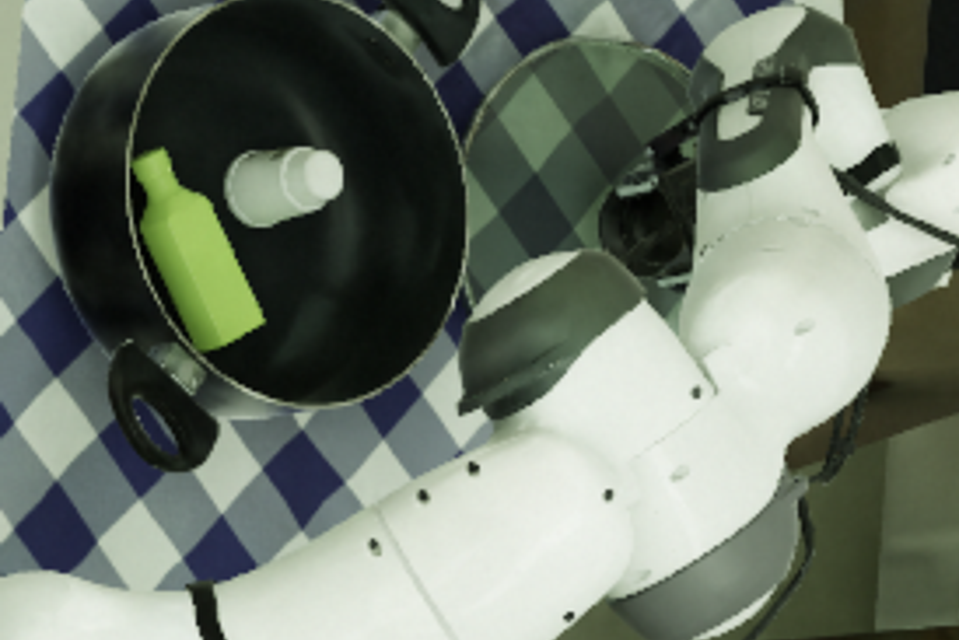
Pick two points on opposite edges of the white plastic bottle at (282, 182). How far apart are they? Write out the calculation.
Actual size ≈ 4.1 cm
Edge pixels: (280, 151), (286, 219)
Size in pixels = sqrt((286 - 280)^2 + (219 - 151)^2) = 68 px
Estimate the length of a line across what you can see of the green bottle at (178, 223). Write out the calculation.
Actual size ≈ 11.8 cm
Edge pixels: (145, 154), (232, 338)
Size in pixels = sqrt((232 - 145)^2 + (338 - 154)^2) = 204 px
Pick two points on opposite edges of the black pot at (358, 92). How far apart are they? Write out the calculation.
Actual size ≈ 24.8 cm
Edge pixels: (227, 0), (360, 401)
Size in pixels = sqrt((360 - 227)^2 + (401 - 0)^2) = 422 px
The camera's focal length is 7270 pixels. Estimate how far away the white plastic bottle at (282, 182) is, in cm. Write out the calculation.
Distance from the camera = focal length * actual size / size in pixels = 7270 * 4.1 / 68 = 438.3 cm
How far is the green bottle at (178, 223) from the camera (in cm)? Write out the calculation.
Distance from the camera = focal length * actual size / size in pixels = 7270 * 11.8 / 204 = 420.5 cm
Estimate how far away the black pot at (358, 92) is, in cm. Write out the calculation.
Distance from the camera = focal length * actual size / size in pixels = 7270 * 24.8 / 422 = 427.2 cm
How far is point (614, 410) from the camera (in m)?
3.747
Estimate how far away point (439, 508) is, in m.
3.679
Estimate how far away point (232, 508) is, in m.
4.252
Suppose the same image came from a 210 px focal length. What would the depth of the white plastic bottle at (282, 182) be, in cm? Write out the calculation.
Distance from the camera = focal length * actual size / size in pixels = 210 * 4.1 / 68 = 12.7 cm
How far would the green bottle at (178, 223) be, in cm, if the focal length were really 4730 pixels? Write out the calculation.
Distance from the camera = focal length * actual size / size in pixels = 4730 * 11.8 / 204 = 273.6 cm
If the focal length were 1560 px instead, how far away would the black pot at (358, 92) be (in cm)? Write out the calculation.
Distance from the camera = focal length * actual size / size in pixels = 1560 * 24.8 / 422 = 91.7 cm
